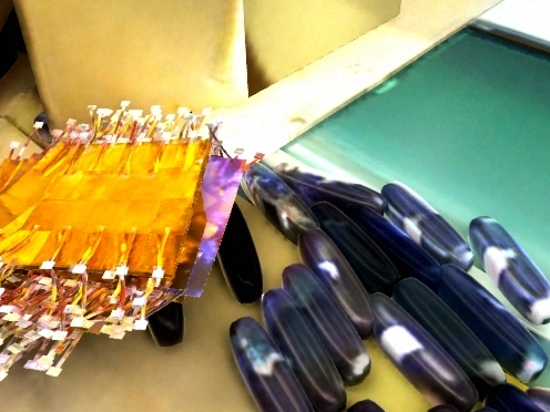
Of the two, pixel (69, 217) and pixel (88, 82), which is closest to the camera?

Pixel (69, 217)

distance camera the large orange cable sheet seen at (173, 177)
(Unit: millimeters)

Around 474 millimeters

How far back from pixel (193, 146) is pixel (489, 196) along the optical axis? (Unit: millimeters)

Around 86 millimeters

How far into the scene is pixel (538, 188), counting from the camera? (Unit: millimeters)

Around 593 millimeters

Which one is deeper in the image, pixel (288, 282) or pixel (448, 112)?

Pixel (448, 112)

